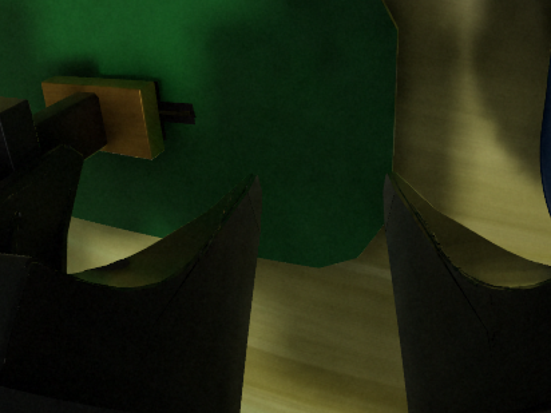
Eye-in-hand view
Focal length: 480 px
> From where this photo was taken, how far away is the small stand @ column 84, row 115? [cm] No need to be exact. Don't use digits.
Eighteen centimetres.
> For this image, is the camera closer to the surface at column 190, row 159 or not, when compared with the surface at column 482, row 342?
Nope.
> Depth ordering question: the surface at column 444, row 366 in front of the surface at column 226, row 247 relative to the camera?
Yep.
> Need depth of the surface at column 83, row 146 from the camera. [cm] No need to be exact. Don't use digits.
Eighteen centimetres.
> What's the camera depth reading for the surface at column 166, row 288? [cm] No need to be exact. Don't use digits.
Seven centimetres.
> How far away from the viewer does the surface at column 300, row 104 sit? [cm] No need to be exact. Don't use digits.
Seventeen centimetres.
